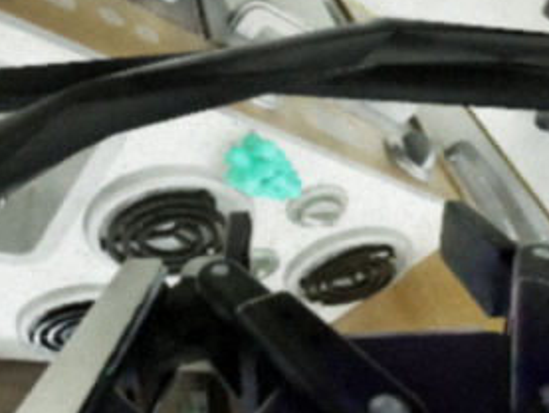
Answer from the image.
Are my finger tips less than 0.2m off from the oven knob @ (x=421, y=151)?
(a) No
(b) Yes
(a) No
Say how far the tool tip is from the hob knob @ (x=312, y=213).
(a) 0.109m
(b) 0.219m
(b) 0.219m
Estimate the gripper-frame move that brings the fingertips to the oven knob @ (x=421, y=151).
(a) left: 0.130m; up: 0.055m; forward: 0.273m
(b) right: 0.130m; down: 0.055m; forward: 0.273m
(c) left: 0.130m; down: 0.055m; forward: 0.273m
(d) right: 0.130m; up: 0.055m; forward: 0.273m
(b) right: 0.130m; down: 0.055m; forward: 0.273m
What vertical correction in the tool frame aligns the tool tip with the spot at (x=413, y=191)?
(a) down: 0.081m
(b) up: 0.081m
(a) down: 0.081m
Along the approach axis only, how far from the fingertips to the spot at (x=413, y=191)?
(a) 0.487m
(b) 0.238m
(b) 0.238m
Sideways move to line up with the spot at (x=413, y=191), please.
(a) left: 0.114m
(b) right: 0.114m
(b) right: 0.114m
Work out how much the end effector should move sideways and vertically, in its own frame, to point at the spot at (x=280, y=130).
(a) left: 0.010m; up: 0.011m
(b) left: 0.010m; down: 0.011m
(b) left: 0.010m; down: 0.011m
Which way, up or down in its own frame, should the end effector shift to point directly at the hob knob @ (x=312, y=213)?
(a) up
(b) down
(b) down
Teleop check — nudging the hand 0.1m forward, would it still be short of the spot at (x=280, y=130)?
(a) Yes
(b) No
(a) Yes
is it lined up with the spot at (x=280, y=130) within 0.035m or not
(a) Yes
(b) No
(a) Yes
